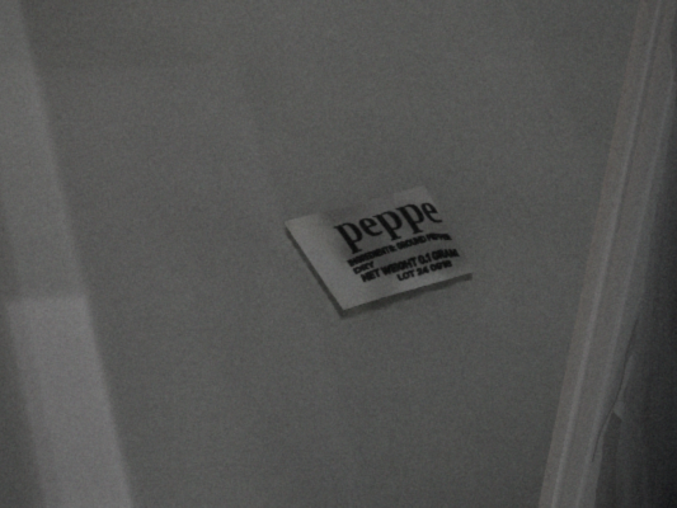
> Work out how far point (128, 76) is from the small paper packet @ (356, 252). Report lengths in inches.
around 2.6 inches
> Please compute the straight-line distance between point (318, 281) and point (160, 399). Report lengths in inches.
around 1.6 inches
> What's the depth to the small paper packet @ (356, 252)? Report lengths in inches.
around 19.9 inches
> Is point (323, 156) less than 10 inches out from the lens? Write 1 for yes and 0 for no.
0
